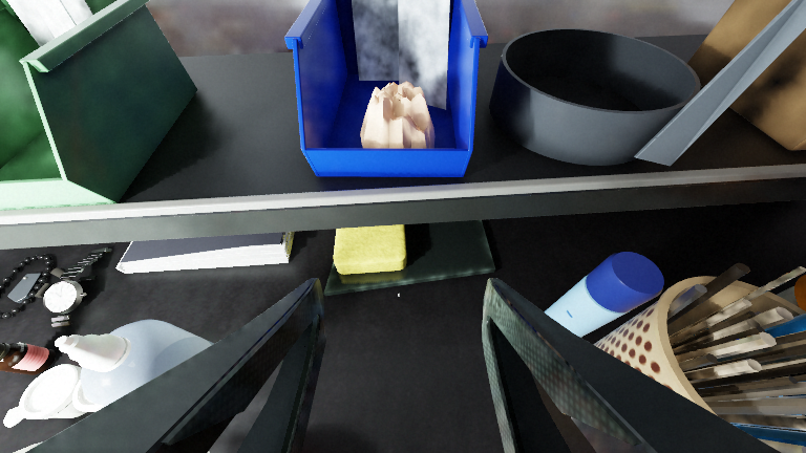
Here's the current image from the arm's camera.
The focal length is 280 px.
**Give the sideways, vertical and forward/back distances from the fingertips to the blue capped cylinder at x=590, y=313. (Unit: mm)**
150 right, then 103 down, then 83 forward

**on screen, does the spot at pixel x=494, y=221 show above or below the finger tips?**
above

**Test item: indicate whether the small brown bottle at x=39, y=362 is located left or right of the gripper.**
left

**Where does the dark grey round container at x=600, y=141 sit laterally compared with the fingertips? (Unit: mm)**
136 right

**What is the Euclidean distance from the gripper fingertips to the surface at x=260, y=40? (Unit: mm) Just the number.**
375

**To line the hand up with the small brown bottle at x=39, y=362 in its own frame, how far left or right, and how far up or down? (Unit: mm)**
371 left, then 196 down

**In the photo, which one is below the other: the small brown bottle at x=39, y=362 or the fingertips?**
the small brown bottle at x=39, y=362

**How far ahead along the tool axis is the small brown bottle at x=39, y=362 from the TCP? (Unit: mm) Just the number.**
102

